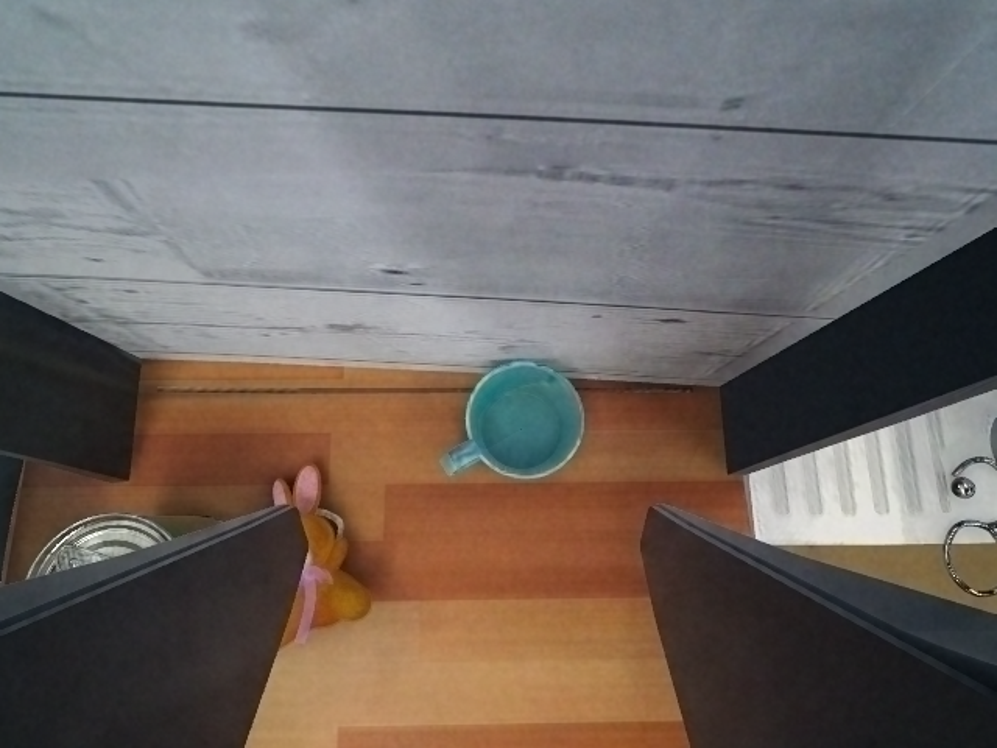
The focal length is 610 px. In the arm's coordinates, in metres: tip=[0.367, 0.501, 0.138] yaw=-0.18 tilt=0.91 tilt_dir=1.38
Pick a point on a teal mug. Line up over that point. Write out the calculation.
Teal mug: pixel (544, 409)
Where the gripper would land: (482, 522)
Gap right in the picture ~ 0.033 m
Gap up in the picture ~ 0.062 m
Picture right, in the arm's axes = (cos(yaw), sin(yaw)) = (cos(-0.18), sin(-0.18)) = (0.984, -0.179)
Picture up, in the arm's axes = (-sin(yaw), cos(yaw)) = (0.179, 0.984)
Move = gap right * picture right + gap up * picture up = 0.033 * (0.984, -0.179) + 0.062 * (0.179, 0.984) = (0.044, 0.055) m
Target = tip + move = (0.367, 0.501) + (0.044, 0.055) = (0.411, 0.556) m
Length of the move = sqrt(0.044**2 + 0.055**2) = 0.070 m
Lined up before moving (within 0.02 m)? 0.070 >= 0.02, so no
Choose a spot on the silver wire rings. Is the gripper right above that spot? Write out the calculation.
Silver wire rings: pixel (951, 569)
Where the gripper would land: (482, 522)
Gap right in the picture ~ 0.248 m
Gap up in the picture ~ -0.024 m
Picture right, in the arm's axes = (cos(yaw), sin(yaw)) = (cos(-0.18), sin(-0.18)) = (0.984, -0.179)
Picture up, in the arm's axes = (-sin(yaw), cos(yaw)) = (0.179, 0.984)
Move = gap right * picture right + gap up * picture up = 0.248 * (0.984, -0.179) + (-0.024) * (0.179, 0.984) = (0.240, -0.068) m
Target = tip + move = (0.367, 0.501) + (0.240, -0.068) = (0.607, 0.433) m
Length of the move = sqrt(0.240**2 + (-0.068)**2) = 0.249 m
Lined up (within 0.02 m)? 0.249 >= 0.02, so no
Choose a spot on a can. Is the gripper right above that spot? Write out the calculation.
Can: pixel (197, 522)
Where the gripper would land: (482, 522)
Gap right in the picture ~ -0.138 m
Gap up in the picture ~ 0.000 m
Picture right, in the arm's axes = (cos(yaw), sin(yaw)) = (cos(-0.18), sin(-0.18)) = (0.984, -0.179)
Picture up, in the arm's axes = (-sin(yaw), cos(yaw)) = (0.179, 0.984)
Move = gap right * picture right + gap up * picture up = -0.138 * (0.984, -0.179) + 0.000 * (0.179, 0.984) = (-0.136, 0.025) m
Target = tip + move = (0.367, 0.501) + (-0.136, 0.025) = (0.231, 0.526) m
Length of the move = sqrt((-0.136)**2 + 0.025**2) = 0.138 m
Lined up (within 0.02 m)? 0.138 >= 0.02, so no
